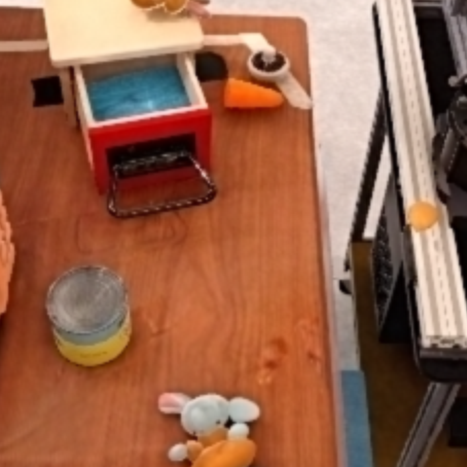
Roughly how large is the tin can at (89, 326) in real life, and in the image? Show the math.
True span ≈ 8.3 cm
Endpoints: (82, 265), (95, 365)
Span in the image = √((95 − 82)² + (365 − 265)²) = 101 px
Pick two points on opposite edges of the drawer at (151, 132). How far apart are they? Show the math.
True span ≈ 11.7 cm
Endpoints: (86, 145), (211, 121)
Span in the image = √((211 − 86)² + (145 − 121)²) = 127 px
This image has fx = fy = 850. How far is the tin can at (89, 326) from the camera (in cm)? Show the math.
Distance = focal length × true span ÷ span in the image = 850 × 8.3 ÷ 101 = 69.9 cm
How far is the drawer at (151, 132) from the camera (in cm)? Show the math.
Distance = focal length × true span ÷ span in the image = 850 × 11.7 ÷ 127 = 78.3 cm
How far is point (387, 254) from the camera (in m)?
1.218
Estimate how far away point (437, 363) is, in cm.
73.9
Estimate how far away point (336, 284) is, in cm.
155.1
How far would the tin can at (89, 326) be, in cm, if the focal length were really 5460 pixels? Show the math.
Distance = focal length × true span ÷ span in the image = 5460 × 8.3 ÷ 101 = 448.7 cm
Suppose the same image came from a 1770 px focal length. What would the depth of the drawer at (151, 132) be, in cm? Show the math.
Distance = focal length × true span ÷ span in the image = 1770 × 11.7 ÷ 127 = 163.1 cm
